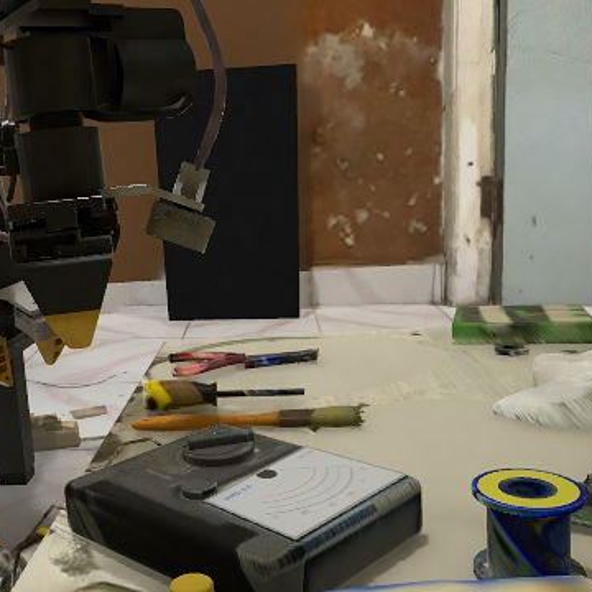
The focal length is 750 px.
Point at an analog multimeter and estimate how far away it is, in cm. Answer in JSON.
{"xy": [259, 510], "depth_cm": 37.8}
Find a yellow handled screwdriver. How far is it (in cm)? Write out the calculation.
Pixel: (153, 392)
Opposite edges: (143, 395), (297, 395)
Apparent span = 297 - 143 = 154 px
True span ≈ 13.5 cm
Distance from the camera = focal length * true span / apparent span = 750 * 13.5 / 154 = 65.7 cm
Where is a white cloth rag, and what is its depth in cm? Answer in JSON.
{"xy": [568, 395], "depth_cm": 55.3}
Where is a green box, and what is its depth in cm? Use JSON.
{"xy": [464, 331], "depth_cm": 83.0}
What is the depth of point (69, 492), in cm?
43.3
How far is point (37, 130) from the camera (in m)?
0.481
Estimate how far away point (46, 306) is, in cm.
47.1
